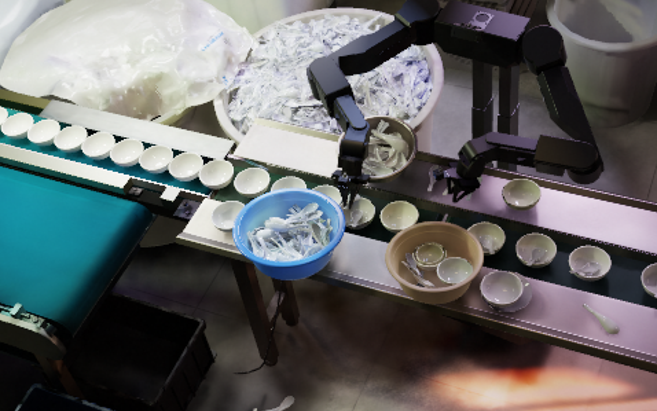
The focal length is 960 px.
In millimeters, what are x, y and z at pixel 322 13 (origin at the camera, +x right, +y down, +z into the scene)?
(-26, -795, 3966)

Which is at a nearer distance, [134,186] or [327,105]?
[327,105]

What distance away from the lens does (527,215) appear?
9.530 ft

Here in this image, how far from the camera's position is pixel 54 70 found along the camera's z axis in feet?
12.00

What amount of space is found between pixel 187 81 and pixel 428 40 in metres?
1.07

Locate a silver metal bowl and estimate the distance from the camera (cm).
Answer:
(388, 127), 312.2 cm

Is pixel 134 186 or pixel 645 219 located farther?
pixel 134 186

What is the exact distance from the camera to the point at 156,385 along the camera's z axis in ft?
12.26

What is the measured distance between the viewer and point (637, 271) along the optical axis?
2.77 metres

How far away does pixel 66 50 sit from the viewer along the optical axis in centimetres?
375.7

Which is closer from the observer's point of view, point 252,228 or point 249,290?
point 252,228

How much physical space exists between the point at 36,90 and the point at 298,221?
54.20 inches

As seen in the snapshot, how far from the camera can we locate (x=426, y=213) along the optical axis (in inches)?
118.41

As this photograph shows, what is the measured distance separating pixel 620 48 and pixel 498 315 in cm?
174.9

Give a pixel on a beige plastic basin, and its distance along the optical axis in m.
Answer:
(410,241), 2.808 m

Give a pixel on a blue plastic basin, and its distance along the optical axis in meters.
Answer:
(303, 198), 2.936 meters

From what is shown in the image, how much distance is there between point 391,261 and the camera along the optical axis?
8.904 ft

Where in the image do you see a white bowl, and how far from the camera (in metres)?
(223, 169), 3.218 metres

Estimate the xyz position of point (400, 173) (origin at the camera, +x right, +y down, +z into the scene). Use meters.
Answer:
(0.228, -0.100, 3.034)

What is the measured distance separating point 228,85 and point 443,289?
147.3 centimetres

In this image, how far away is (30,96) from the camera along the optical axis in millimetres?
3562
